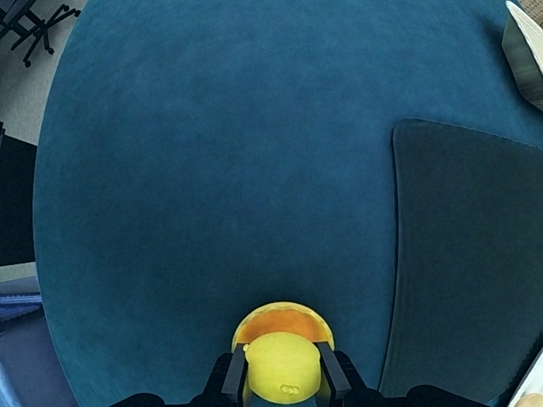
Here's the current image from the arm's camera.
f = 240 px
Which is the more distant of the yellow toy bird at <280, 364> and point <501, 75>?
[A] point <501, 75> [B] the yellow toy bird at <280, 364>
[A]

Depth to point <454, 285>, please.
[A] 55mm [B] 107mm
[B]

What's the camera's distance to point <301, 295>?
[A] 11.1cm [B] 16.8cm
[A]

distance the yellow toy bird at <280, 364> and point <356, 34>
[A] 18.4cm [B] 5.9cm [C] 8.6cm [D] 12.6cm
[A]

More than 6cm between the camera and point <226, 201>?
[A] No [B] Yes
[B]

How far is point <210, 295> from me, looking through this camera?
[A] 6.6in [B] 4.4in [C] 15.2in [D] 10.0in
[B]

